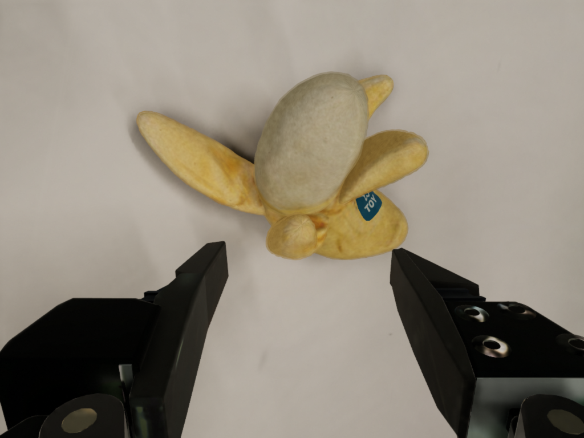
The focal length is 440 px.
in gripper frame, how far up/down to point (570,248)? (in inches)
down: 3.0
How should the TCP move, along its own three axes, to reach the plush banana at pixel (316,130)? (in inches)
right: 0.2 / up: 1.5 / forward: 0.9
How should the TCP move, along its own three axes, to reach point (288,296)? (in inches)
left: 0.2 / down: 2.5 / forward: 3.5
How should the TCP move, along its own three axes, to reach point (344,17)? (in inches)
right: 0.8 / up: 3.2 / forward: 4.0
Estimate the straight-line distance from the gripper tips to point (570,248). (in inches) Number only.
11.5
